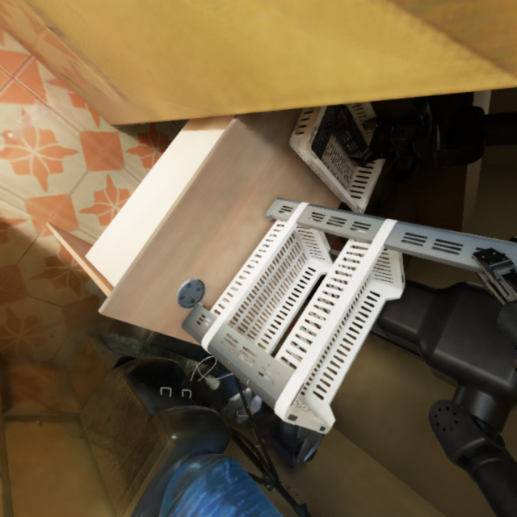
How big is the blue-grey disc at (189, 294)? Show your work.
Physical size ≈ 7.2 cm
Edge pixels: (179, 305), (202, 281)
Size in the image = √((202 - 179)² + (305 - 281)²) = 33 px
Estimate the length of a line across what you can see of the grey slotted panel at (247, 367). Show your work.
Physical size ≈ 6.6 cm
Edge pixels: (239, 379), (261, 349)
Size in the image = √((261 - 239)² + (379 - 349)²) = 37 px
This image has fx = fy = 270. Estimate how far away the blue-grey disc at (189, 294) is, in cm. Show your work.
Distance from the camera = focal length · physical size / size in the image = 270 · 7.2 / 33 = 58.9 cm
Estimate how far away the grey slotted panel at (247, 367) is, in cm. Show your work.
Distance from the camera = focal length · physical size / size in the image = 270 · 6.6 / 37 = 48.2 cm
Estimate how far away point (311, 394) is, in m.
0.65
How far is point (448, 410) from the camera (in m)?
0.62
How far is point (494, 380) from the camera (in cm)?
59.6
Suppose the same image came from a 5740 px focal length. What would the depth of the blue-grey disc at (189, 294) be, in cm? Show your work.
Distance from the camera = focal length · physical size / size in the image = 5740 · 7.2 / 33 = 1252.4 cm
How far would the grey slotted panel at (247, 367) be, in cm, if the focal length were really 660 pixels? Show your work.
Distance from the camera = focal length · physical size / size in the image = 660 · 6.6 / 37 = 117.7 cm
